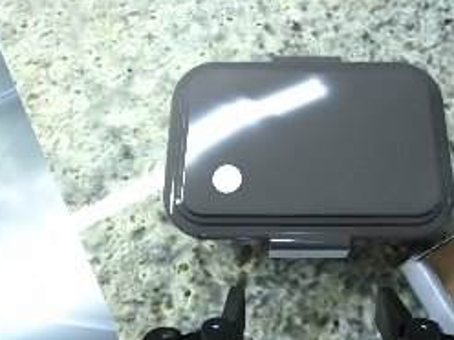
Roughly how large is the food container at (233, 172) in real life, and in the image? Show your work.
Real span ~ 18.1 cm
Edge pixels: (166, 156), (450, 156)
Span in pixels = 450 - 166 = 284 px
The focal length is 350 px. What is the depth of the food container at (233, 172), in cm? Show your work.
Depth = focal length * real span / span in pixels = 350 * 18.1 / 284 = 22.3 cm
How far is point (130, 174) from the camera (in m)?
0.29
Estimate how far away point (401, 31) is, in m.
0.33
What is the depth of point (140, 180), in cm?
28.9
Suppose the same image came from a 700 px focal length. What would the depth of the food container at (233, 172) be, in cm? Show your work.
Depth = focal length * real span / span in pixels = 700 * 18.1 / 284 = 44.6 cm
